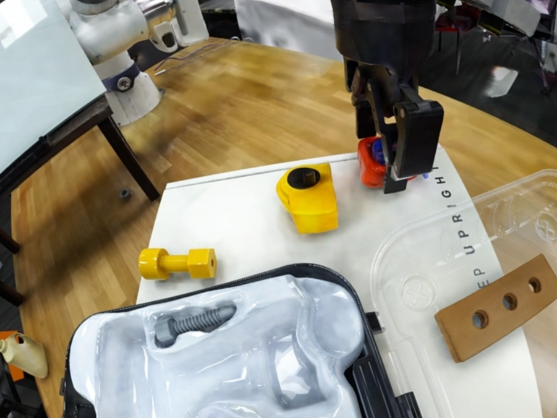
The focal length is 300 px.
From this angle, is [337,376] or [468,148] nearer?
[337,376]

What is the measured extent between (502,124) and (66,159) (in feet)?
3.432

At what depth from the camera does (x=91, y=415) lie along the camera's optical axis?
0.524ft

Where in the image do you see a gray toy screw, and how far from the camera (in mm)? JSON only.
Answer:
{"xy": [172, 327], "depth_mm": 179}

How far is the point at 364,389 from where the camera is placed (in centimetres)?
15.2

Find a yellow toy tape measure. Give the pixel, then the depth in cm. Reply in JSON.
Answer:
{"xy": [311, 208], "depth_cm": 24.1}

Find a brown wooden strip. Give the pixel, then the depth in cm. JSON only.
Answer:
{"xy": [536, 272], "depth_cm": 17.7}

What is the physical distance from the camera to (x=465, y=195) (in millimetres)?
257

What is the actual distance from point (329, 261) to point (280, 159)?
0.948 feet

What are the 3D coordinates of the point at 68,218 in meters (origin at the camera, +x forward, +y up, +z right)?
(0.533, -0.024, -0.438)

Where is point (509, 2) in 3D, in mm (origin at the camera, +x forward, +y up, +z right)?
(116, 124, 142)

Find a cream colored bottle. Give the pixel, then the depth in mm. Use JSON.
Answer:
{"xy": [22, 359], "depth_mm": 286}

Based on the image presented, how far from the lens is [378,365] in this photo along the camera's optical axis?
0.153 metres

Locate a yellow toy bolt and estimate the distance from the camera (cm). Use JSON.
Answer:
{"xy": [194, 262], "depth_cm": 24.3}

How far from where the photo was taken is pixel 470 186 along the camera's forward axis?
39.1 centimetres

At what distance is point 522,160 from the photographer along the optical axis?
0.395 m

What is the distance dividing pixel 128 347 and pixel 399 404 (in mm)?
193

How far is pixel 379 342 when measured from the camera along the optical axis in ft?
0.645

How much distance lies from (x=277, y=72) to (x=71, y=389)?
74.4 centimetres

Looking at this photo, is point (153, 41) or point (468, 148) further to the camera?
point (153, 41)

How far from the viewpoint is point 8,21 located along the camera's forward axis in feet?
0.974

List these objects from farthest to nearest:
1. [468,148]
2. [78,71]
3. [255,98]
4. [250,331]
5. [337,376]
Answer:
[255,98], [468,148], [78,71], [250,331], [337,376]
